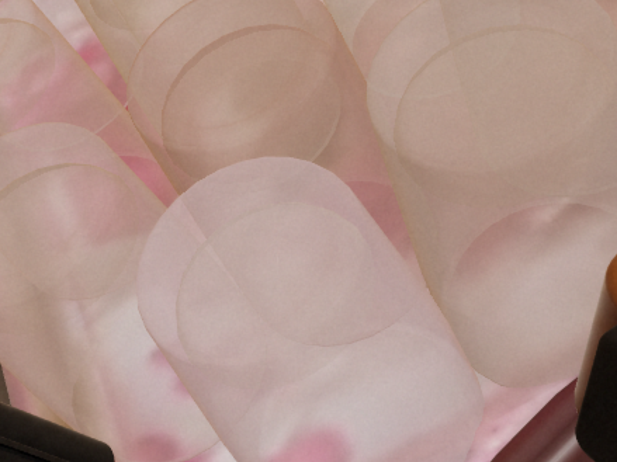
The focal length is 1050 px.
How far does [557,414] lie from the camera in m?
0.213

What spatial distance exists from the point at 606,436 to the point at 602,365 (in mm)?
11

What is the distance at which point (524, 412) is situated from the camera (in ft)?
0.829

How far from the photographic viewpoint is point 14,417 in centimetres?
14.5

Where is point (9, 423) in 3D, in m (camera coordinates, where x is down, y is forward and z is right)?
(0.026, 0.143, -0.040)

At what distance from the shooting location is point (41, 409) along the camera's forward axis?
0.303 metres

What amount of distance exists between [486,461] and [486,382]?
2.7cm

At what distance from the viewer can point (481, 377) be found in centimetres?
27.4

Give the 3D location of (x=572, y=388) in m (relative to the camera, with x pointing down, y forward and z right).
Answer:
(0.032, 0.215, 0.055)

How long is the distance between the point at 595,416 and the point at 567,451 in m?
0.095

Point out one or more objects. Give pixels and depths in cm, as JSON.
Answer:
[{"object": "drinking glass", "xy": [280, 367], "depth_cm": 19.5}]

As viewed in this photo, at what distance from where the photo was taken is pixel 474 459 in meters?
0.250

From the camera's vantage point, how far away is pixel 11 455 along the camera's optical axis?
13.9 cm

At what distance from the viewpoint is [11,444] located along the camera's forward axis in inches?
5.48
